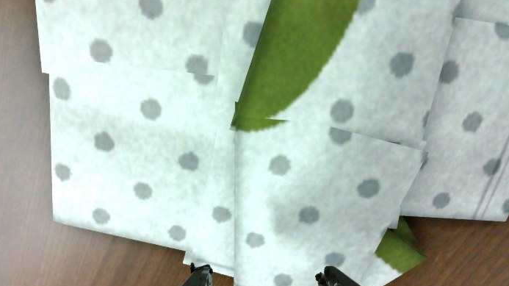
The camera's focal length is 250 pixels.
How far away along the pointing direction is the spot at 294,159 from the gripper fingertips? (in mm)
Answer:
About 26 mm.
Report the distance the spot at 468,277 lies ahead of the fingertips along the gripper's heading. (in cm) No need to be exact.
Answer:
The spot at 468,277 is 5 cm ahead.
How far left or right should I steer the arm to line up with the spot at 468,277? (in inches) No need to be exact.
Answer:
Should be 5 in right.
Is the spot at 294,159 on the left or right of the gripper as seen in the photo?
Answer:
The answer is right.
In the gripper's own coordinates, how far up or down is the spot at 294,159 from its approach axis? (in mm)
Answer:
You'd move 33 mm up.
